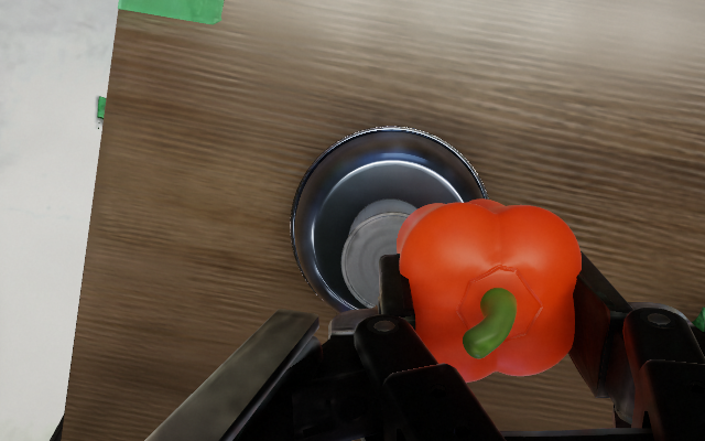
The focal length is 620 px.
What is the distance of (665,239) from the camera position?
35.7 centimetres

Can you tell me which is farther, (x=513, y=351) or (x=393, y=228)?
(x=393, y=228)

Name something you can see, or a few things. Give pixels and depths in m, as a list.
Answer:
- orange pepper [485,289]: 0.143 m

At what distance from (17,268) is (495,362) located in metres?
1.15

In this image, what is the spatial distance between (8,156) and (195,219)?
2.916 ft

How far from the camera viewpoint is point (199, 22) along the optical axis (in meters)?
0.35

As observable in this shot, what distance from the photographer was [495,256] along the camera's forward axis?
144 mm

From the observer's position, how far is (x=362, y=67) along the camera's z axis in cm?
35.4

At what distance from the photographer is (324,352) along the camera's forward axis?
12.5 centimetres

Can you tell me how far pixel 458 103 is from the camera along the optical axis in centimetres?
35.4

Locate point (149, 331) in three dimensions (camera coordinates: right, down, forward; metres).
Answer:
(-0.124, 0.068, 0.378)

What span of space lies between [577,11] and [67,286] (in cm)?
102.4

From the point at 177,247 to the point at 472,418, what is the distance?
12.09 inches

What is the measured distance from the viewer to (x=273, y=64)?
35.6cm

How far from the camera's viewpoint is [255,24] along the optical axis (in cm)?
35.4

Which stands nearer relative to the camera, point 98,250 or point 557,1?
point 557,1

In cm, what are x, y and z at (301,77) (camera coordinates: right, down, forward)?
(-3.0, -8.2, 35.6)

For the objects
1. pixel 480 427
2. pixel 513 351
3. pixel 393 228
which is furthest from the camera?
pixel 393 228
